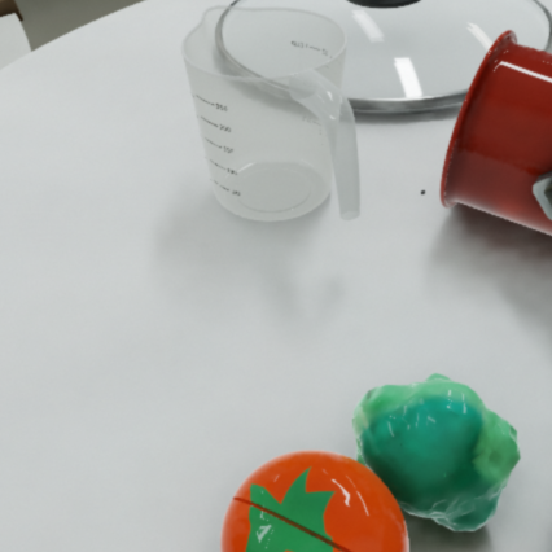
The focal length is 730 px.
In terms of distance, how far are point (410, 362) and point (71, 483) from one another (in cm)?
14.9

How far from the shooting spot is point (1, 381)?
32.0 centimetres

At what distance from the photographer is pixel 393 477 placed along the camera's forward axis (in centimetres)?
23.5

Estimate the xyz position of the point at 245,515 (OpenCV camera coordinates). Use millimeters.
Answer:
(-9, 73, 216)

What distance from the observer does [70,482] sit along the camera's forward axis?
0.28 m

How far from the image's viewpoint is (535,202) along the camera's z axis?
0.34 m

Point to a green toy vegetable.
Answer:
[408, 441]

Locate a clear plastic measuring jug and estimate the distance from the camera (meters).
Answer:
[259,118], 0.348 meters

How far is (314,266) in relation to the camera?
37.0 centimetres

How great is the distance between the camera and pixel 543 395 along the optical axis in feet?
0.98

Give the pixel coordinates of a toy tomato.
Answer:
(283, 533)

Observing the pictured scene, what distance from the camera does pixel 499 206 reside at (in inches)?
14.05

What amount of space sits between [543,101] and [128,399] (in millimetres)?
223

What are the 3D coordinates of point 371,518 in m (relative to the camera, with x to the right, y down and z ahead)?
(0.028, 0.071, 0.209)

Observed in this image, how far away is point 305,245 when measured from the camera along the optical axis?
15.06 inches
